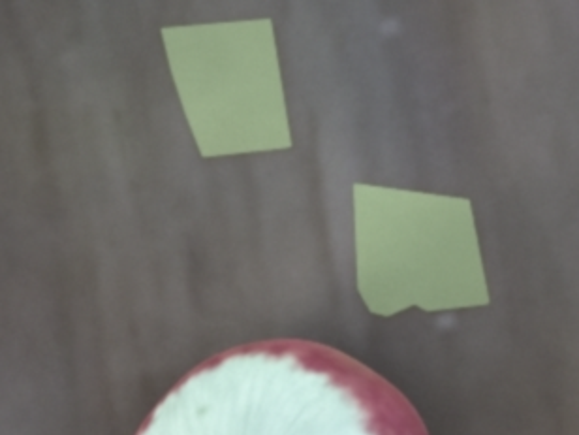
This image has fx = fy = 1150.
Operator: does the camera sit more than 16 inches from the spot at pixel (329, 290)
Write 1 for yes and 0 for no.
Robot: 0
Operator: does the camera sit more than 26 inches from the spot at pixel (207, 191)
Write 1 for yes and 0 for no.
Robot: 0
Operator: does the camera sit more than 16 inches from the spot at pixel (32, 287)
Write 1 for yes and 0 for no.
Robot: 0
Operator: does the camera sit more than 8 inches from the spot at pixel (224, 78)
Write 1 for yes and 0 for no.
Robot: 1
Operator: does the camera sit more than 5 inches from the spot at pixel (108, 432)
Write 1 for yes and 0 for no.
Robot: 1
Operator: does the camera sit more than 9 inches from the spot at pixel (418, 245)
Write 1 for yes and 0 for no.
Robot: 1
